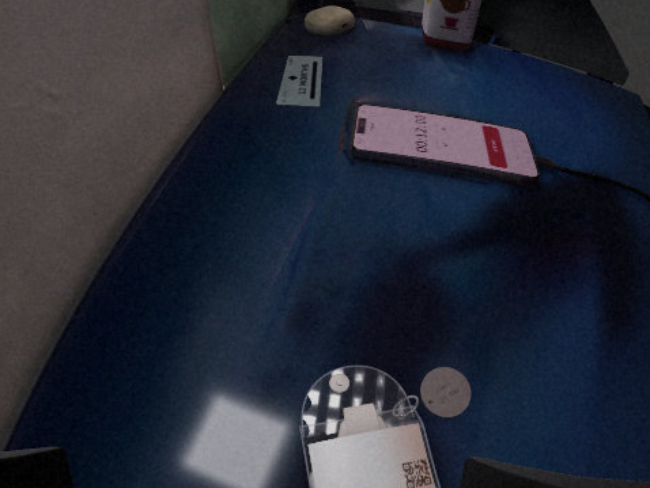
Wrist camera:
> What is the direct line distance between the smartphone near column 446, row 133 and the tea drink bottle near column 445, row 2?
7.5 in.
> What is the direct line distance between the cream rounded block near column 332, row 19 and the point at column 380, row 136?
8.3 in.
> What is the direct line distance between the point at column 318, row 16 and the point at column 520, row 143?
10.8 in.
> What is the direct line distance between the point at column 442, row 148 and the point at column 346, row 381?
8.1 in.
